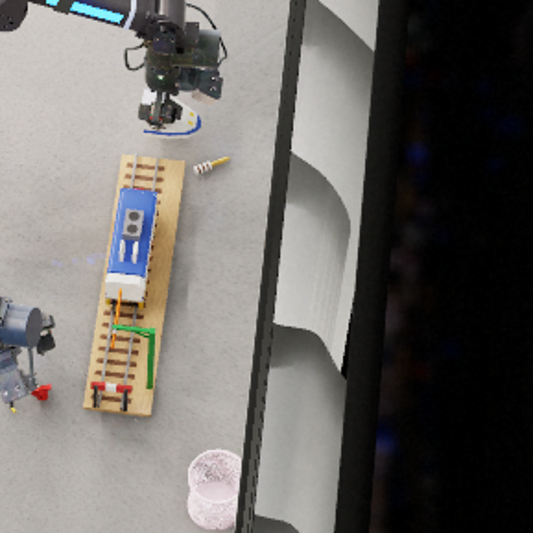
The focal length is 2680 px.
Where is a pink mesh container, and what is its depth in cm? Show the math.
Pixel: (213, 504)
Opposite edges: (209, 529), (216, 450)
Size in the image = sqrt((216 - 209)**2 + (529 - 450)**2) = 79 px
Real size ~ 12.5 cm
Depth = focal length * real size / size in the image = 2680 * 12.5 / 79 = 424.1 cm
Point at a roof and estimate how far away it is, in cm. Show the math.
Pixel: (133, 229)
Opposite edges: (114, 230), (151, 235)
Size in the image = sqrt((151 - 114)**2 + (235 - 230)**2) = 37 px
Real size ~ 5.9 cm
Depth = focal length * real size / size in the image = 2680 * 5.9 / 37 = 427.4 cm
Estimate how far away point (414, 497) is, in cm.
301.0
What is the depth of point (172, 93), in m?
4.300
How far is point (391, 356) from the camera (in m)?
3.769
